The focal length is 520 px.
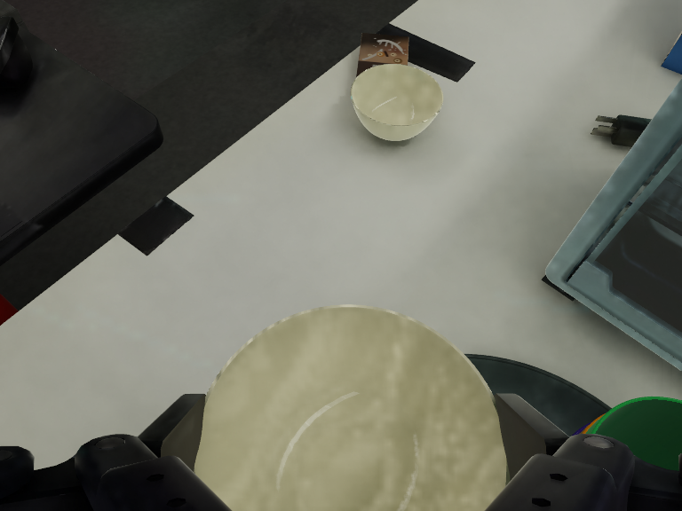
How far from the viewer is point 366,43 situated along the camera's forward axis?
1.712 feet

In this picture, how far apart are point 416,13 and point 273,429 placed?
21.47 inches

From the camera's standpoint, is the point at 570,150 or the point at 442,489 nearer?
the point at 442,489

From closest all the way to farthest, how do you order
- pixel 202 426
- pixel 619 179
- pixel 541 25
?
pixel 202 426 < pixel 619 179 < pixel 541 25

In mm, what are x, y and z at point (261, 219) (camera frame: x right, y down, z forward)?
(-65, -29, 423)

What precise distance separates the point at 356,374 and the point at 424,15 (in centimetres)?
52.4

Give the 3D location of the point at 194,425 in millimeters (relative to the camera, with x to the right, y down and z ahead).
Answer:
(-37, 43, 129)

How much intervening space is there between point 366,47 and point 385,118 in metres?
0.09

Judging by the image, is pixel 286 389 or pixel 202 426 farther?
pixel 286 389

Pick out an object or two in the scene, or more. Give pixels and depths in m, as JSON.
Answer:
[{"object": "cream bowl", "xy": [382, 101], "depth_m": 0.491}]

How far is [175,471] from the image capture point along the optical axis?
2.98 inches

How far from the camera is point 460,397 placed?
0.500 feet

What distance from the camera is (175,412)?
12.4cm

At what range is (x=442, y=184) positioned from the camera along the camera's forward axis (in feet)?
1.47

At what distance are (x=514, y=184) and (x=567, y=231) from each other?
0.06 metres

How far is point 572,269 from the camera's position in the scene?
1.121 ft

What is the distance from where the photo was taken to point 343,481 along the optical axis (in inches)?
6.30

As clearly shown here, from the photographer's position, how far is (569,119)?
0.50 metres
